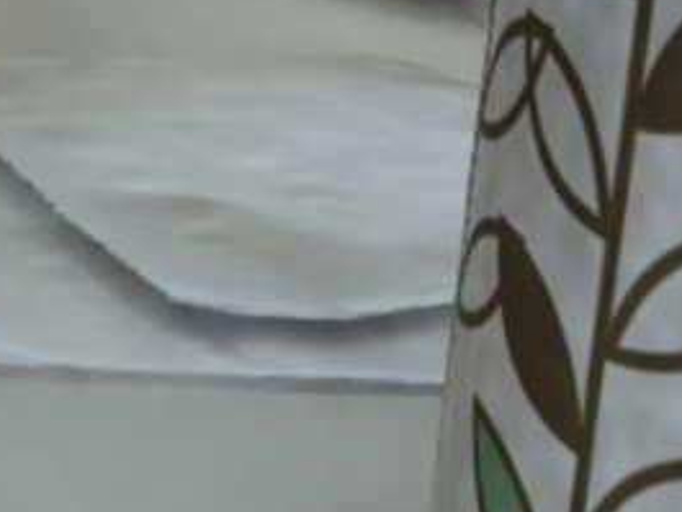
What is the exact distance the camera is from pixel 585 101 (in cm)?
8.6

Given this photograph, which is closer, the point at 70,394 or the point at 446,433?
the point at 446,433

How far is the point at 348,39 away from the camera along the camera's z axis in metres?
0.389

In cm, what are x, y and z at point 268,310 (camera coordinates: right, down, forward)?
(-1.0, 0.7, 21.3)

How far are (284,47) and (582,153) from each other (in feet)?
0.946

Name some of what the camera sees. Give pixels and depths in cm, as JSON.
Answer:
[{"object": "napkin", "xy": [292, 227], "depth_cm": 24.6}]

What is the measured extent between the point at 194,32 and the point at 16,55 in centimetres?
5.5

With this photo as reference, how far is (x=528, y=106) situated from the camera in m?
0.093

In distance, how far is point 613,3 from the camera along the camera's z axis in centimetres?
8.3

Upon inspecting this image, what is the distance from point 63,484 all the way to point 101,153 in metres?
0.097

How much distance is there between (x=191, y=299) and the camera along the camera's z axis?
0.693 feet

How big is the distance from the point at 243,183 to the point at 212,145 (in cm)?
1.8

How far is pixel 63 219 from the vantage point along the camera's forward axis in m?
0.242

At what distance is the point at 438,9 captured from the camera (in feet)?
1.439

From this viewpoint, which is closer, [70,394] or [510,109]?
[510,109]

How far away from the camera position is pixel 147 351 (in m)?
0.206

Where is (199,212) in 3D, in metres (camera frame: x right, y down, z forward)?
(-0.022, -0.007, 0.245)
